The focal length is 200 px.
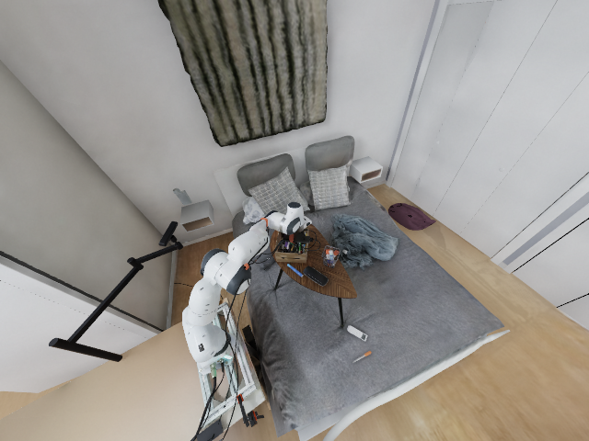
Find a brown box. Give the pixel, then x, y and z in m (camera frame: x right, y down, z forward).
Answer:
(282,256), at (-0.073, 0.232, 1.261)

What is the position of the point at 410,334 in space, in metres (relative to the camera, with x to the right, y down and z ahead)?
(0.797, 0.785, 1.355)

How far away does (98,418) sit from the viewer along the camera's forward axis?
0.979m

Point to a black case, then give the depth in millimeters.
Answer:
(317,277), 1172 millimeters

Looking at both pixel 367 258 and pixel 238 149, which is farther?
pixel 238 149

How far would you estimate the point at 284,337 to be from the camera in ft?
4.686

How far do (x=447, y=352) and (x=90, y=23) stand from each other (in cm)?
310.4

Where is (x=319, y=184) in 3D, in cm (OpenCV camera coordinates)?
(28.0, -40.2, 218.7)

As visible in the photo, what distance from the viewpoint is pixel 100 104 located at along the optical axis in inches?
59.36

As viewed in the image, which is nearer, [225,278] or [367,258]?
[225,278]

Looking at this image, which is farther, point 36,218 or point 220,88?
point 220,88

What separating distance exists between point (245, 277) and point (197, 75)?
1.679 meters

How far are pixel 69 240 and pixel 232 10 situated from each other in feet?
6.215

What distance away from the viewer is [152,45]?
1.395 metres

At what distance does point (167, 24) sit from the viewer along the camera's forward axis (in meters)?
1.354

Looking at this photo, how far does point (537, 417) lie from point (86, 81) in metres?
3.887

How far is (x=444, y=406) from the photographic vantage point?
141.6 centimetres

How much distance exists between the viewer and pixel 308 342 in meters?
1.386

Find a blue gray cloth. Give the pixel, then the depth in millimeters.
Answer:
[357, 250], 1796 millimeters

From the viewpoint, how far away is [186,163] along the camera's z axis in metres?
2.002
